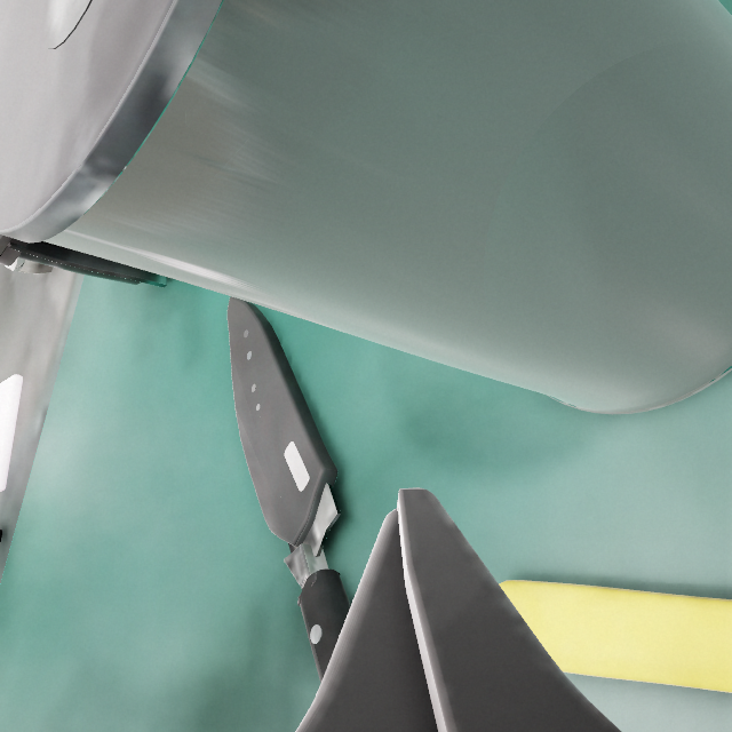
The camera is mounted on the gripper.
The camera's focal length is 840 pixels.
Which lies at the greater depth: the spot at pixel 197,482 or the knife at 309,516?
spot at pixel 197,482

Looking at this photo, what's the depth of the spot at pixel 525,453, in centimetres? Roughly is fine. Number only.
29

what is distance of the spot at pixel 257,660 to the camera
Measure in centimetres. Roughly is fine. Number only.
37

